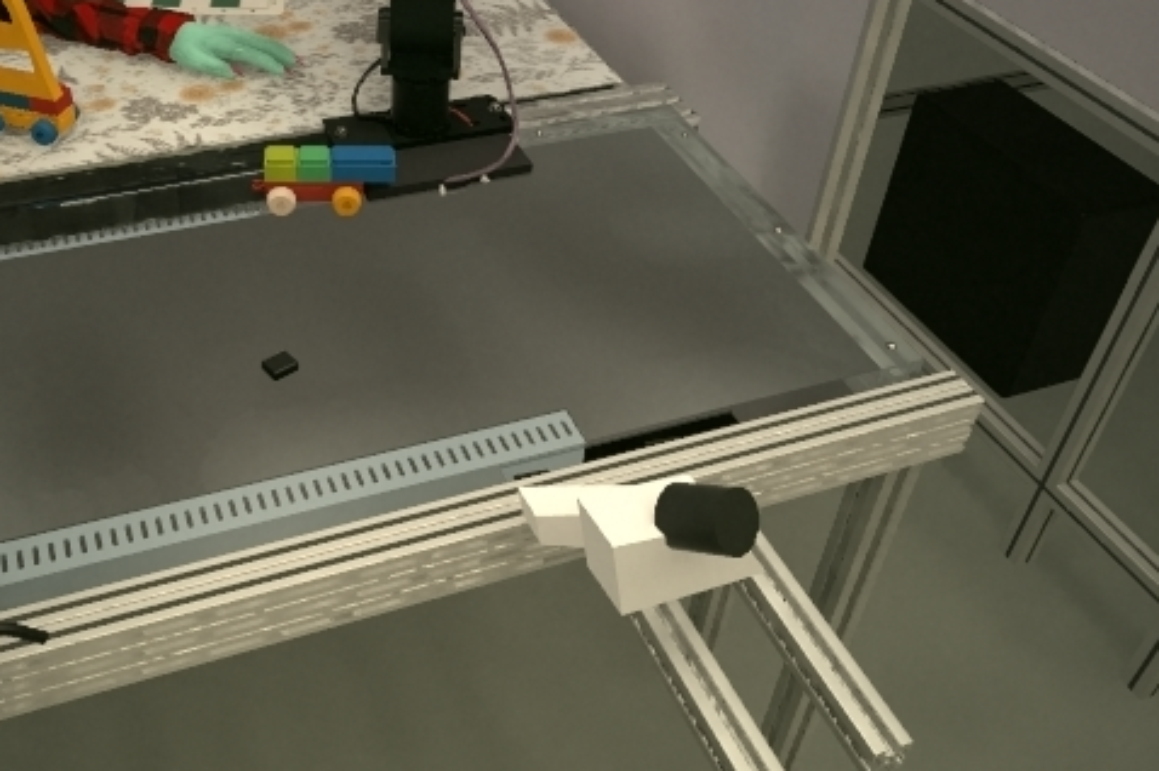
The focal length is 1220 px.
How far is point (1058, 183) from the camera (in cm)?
200.2
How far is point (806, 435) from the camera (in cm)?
97.6
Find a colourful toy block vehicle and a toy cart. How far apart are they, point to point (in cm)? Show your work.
Colourful toy block vehicle: at (15, 100), depth ~ 129.7 cm
Toy cart: at (350, 163), depth ~ 119.1 cm
Gap across the image ~ 37.1 cm
Depth gap = 129.7 - 119.1 = 10.6 cm
Distance = sqrt(gap across the image**2 + depth gap**2) = sqrt(37.1**2 + 10.6**2) = 38.6 cm
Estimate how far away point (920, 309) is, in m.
2.333
